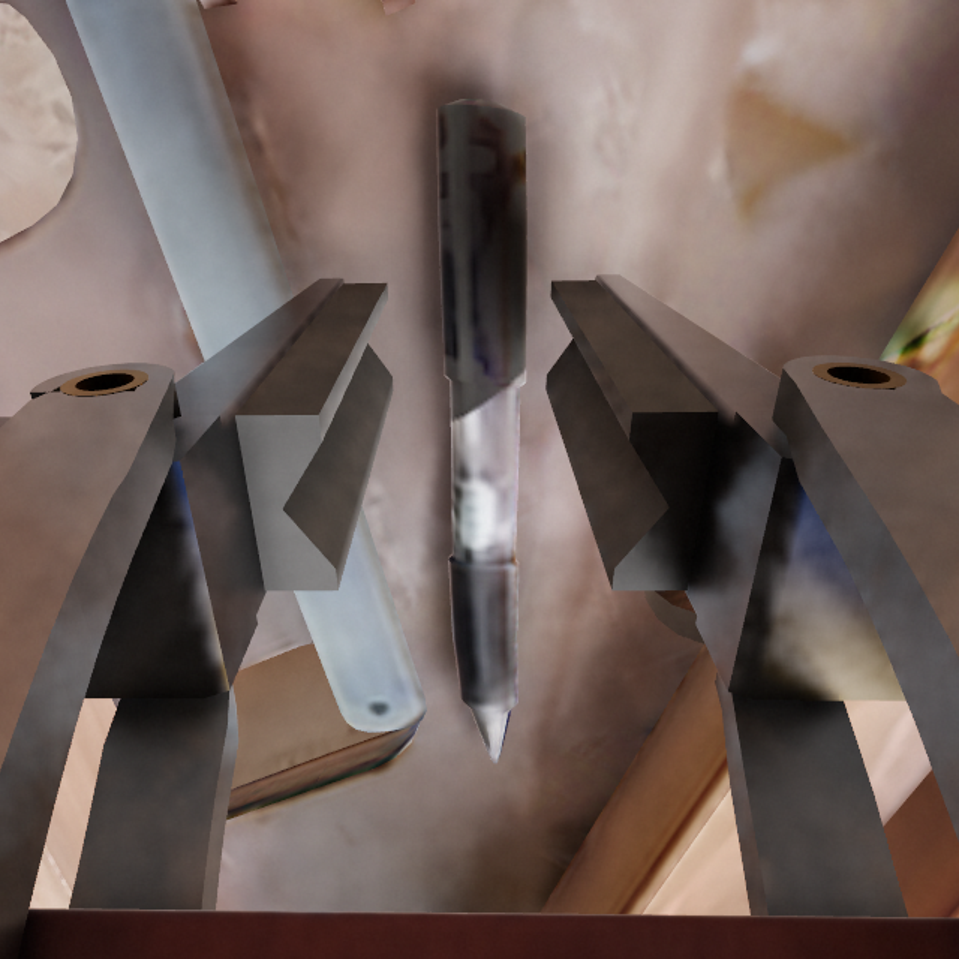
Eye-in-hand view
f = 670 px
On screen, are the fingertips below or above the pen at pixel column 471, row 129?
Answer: Below.
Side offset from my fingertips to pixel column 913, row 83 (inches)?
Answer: Right: 3.0 inches.
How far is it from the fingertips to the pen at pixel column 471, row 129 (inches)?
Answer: About 1.3 inches.
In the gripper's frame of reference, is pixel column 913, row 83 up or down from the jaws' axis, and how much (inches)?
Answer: Up: 1.6 inches.
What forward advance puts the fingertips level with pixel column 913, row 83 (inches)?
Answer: About 0.8 inches.
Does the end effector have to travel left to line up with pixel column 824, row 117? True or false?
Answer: False.
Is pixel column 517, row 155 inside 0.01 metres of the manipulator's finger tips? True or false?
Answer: False.
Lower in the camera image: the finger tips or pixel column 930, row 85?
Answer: The finger tips.
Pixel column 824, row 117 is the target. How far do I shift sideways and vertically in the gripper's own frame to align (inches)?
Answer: Right: 2.5 inches and up: 1.4 inches.
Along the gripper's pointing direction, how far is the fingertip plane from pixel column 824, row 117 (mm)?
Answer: About 20 millimetres.
